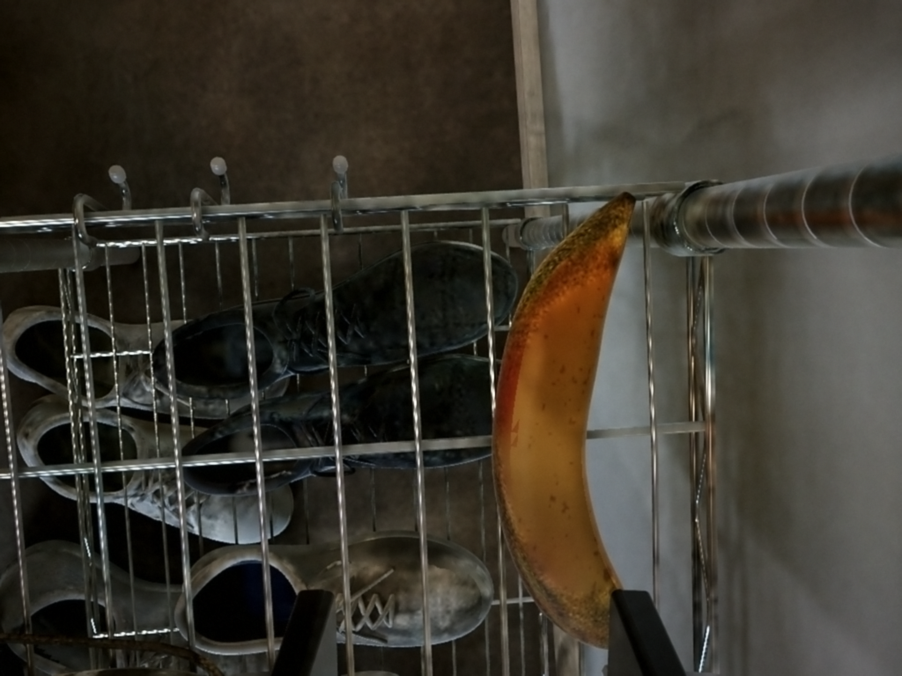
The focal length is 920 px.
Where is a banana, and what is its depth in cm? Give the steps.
Position in the image: (544, 407)
Edge pixels: (554, 623), (566, 236)
Size in the image = sqrt((566 - 554)^2 + (623 - 236)^2) = 387 px
Physical size: about 14.0 cm
Depth = focal length * physical size / size in the image = 920 * 14.0 / 387 = 33.3 cm
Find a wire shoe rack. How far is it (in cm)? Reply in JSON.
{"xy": [868, 198], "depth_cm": 20.9}
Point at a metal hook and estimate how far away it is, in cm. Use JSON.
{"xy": [77, 222], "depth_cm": 32.9}
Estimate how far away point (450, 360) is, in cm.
75.0
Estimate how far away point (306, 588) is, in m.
0.69
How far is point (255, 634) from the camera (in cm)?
73.5
